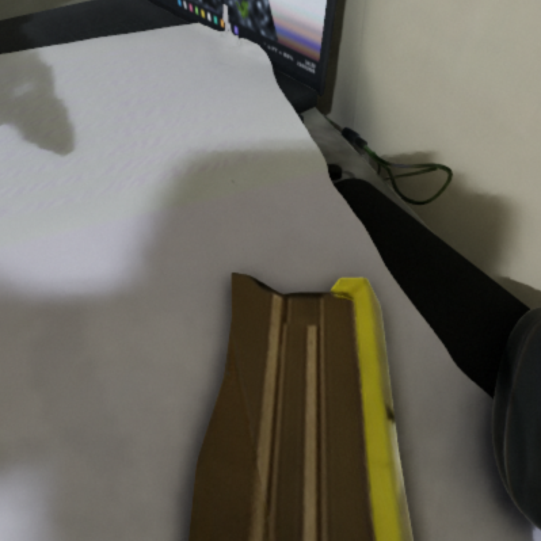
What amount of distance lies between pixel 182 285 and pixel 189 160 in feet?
0.319

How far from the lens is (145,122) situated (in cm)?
26.8

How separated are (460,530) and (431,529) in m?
0.010

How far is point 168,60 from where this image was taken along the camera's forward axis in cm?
33.9

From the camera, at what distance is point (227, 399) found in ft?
0.407

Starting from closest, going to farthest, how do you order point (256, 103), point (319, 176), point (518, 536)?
point (518, 536) < point (319, 176) < point (256, 103)

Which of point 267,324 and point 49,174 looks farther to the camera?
point 49,174

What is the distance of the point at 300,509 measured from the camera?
9.3 centimetres

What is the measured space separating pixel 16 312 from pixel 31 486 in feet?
0.284

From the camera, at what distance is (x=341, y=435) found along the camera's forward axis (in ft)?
0.352

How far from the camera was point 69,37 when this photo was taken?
0.396m

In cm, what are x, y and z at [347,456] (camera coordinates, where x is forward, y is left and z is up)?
(10.2, -3.0, -7.1)

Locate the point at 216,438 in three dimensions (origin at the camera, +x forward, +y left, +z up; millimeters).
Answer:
(114, 20, -67)

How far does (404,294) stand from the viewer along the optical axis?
15.5 cm

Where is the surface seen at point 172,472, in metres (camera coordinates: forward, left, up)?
(0.113, 0.037, -0.080)

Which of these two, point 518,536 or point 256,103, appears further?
point 256,103

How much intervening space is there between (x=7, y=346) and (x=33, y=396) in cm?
3.3

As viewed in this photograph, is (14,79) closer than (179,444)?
No

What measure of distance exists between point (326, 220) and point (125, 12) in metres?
0.400

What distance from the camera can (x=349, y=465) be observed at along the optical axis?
0.327 feet

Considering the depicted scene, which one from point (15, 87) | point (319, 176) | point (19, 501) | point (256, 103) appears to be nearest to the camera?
point (19, 501)

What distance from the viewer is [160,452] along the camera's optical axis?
0.118 m

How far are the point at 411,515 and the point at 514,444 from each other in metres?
0.045
